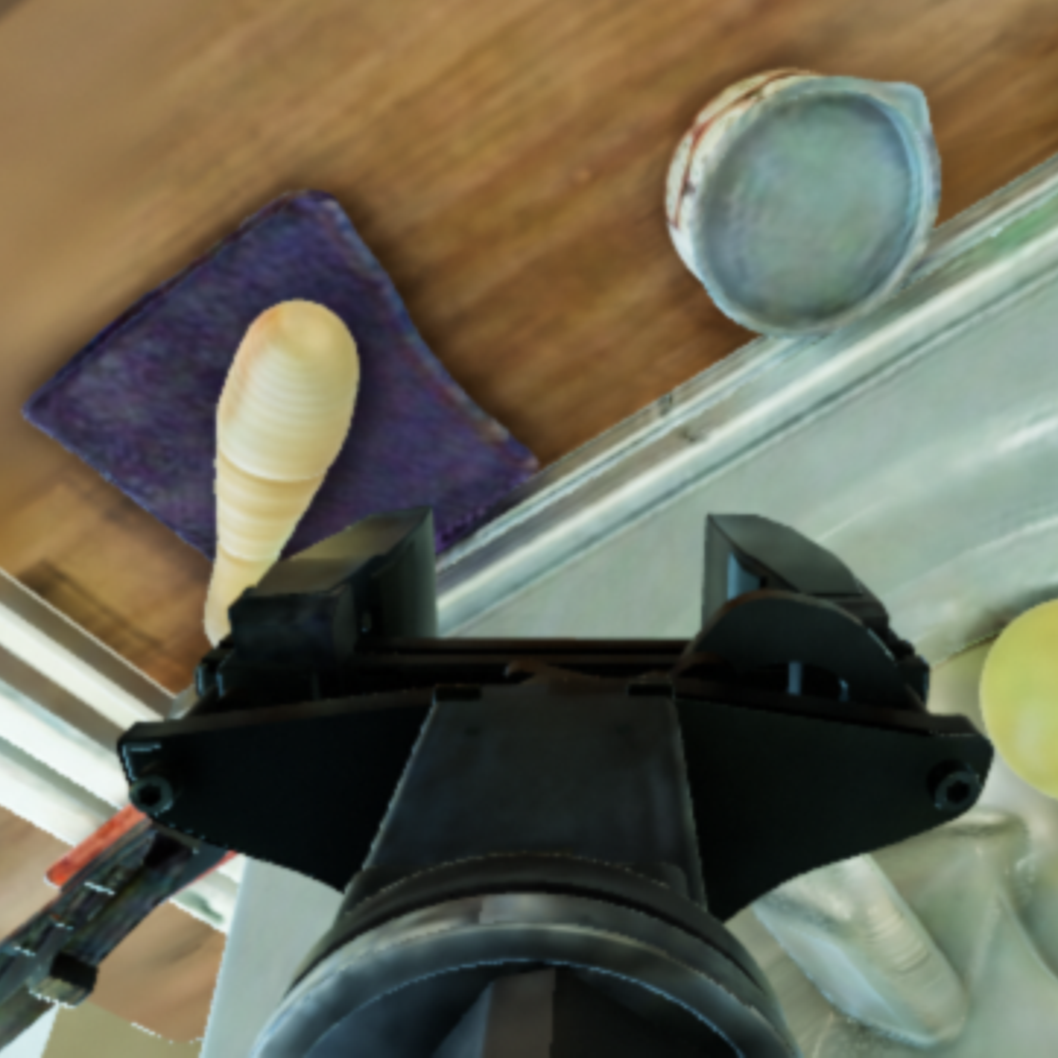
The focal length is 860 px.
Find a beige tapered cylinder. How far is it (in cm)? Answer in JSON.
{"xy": [273, 410], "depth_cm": 20.9}
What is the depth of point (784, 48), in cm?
23.0
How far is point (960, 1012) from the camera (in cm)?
21.6
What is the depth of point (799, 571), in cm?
12.3
